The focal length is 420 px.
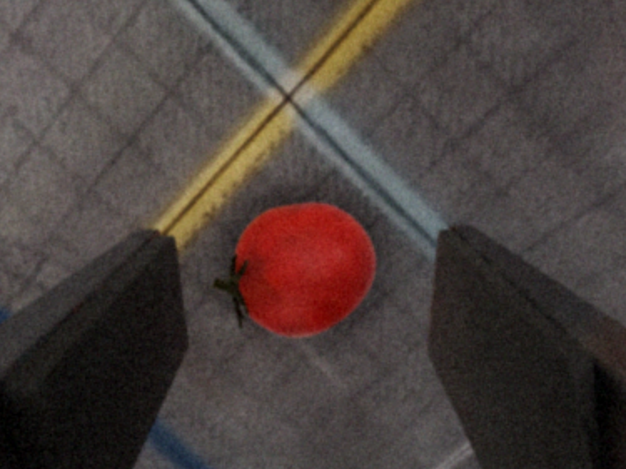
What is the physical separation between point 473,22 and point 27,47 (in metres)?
0.105

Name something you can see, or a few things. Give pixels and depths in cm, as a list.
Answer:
- red tomato (321, 252): 8.4 cm

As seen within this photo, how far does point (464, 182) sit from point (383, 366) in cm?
5.6

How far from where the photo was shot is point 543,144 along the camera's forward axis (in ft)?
0.344

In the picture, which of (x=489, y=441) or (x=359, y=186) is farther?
(x=359, y=186)

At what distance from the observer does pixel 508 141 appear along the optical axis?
0.350ft

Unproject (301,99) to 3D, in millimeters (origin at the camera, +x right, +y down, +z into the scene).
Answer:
(-3, -33, 106)

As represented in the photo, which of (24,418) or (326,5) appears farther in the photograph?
(326,5)

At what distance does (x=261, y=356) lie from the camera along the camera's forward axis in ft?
0.403

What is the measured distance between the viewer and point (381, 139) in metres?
0.109

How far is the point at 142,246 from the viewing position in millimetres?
66

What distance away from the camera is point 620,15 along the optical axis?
0.330 feet

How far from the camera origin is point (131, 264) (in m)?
0.060

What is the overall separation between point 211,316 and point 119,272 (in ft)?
0.215

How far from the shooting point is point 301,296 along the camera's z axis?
8.4cm

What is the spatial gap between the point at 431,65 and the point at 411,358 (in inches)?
3.05

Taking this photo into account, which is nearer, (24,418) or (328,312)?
(24,418)

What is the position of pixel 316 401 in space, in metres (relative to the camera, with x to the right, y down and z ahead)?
(0.001, 0.052, 0.127)
